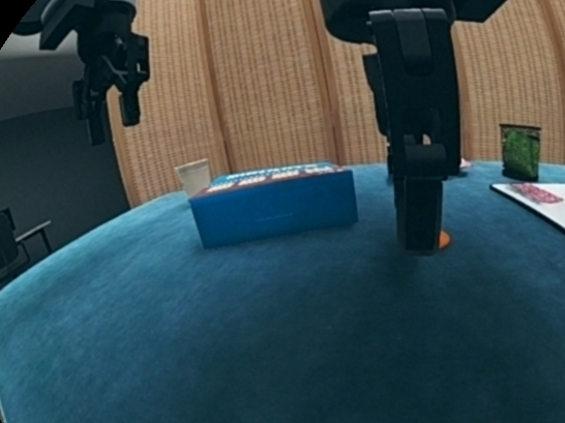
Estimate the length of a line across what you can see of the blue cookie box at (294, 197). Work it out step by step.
True span ~ 16.3 cm
Opposite edges: (193, 216), (354, 187)
Span in the image = sqrt((354 - 193)**2 + (216 - 187)**2) = 164 px
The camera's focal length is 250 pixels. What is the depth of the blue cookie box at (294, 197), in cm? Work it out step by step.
Depth = focal length * true span / span in the image = 250 * 16.3 / 164 = 24.8 cm
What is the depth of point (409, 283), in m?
0.142
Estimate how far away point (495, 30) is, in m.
0.476
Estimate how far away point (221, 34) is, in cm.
77.8
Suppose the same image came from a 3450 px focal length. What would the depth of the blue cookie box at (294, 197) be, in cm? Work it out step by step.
Depth = focal length * true span / span in the image = 3450 * 16.3 / 164 = 342.9 cm
